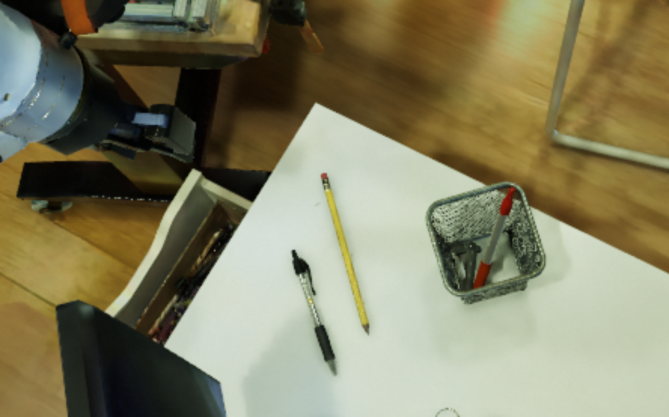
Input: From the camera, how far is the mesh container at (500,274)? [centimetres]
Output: 100.8
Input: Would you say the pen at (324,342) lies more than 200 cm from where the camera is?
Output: No
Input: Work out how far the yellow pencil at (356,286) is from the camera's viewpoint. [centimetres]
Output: 102.5
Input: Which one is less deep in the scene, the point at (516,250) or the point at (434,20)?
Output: point at (516,250)
